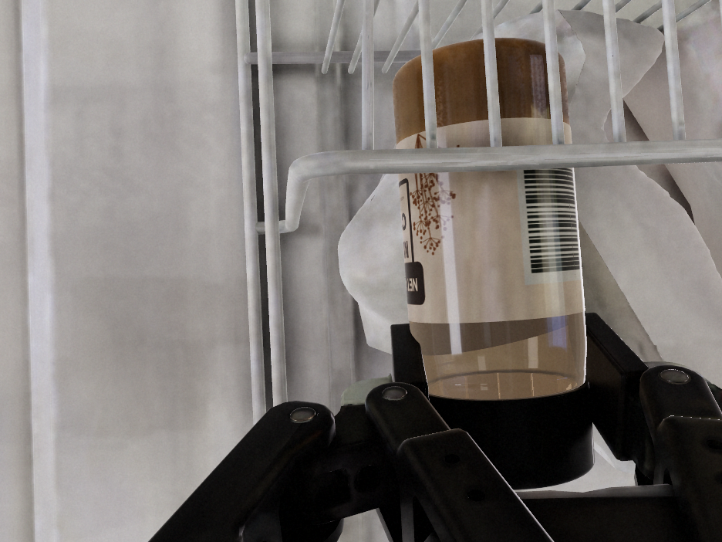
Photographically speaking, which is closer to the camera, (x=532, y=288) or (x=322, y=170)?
(x=322, y=170)

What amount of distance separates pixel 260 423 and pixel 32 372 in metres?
0.15

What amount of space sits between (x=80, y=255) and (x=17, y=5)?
0.10 m

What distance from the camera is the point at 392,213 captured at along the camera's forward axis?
0.19m

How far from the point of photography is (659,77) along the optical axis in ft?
0.74

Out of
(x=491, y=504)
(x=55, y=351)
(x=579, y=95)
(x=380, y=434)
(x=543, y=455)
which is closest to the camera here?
(x=491, y=504)

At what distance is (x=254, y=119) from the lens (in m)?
0.24

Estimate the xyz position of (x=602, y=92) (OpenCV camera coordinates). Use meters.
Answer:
(0.073, -0.054, 0.186)

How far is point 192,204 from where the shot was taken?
0.23 m

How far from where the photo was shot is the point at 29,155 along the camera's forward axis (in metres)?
0.23

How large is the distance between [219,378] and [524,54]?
0.515ft

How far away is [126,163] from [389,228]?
4.27 inches

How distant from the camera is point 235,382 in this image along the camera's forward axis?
0.23m

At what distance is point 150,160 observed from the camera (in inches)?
9.18

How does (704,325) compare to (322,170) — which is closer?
(322,170)

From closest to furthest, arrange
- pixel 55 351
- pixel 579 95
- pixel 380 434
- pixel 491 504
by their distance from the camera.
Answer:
pixel 491 504 < pixel 380 434 < pixel 579 95 < pixel 55 351

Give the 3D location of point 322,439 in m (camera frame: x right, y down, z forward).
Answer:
(-0.007, 0.031, 0.114)

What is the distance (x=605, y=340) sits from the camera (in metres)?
0.15

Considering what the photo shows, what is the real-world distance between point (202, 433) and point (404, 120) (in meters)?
0.14

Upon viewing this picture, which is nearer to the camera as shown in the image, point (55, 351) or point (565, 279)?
point (565, 279)

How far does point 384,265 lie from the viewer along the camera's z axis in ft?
0.62

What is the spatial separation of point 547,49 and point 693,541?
0.303 ft

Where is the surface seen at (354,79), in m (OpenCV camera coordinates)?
(-0.003, -0.078, 0.251)
